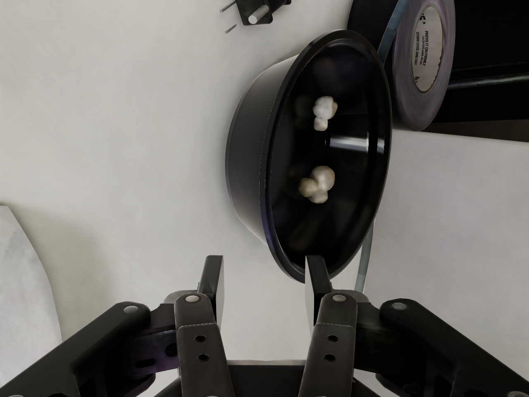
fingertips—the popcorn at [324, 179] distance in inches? 8.9 inches
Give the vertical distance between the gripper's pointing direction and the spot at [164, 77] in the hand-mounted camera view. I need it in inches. up by 2.8 inches
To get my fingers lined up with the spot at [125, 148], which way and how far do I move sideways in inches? left by 3.1 inches
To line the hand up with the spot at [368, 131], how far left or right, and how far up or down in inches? right by 3.5 inches, up by 0.6 inches
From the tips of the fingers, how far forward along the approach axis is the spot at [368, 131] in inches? 9.6 inches
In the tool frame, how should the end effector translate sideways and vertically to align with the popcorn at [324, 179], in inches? right by 1.9 inches, down by 0.8 inches
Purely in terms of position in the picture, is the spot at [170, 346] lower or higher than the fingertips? lower
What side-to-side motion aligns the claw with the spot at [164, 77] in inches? left by 2.3 inches
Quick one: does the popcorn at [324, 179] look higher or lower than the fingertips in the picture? higher
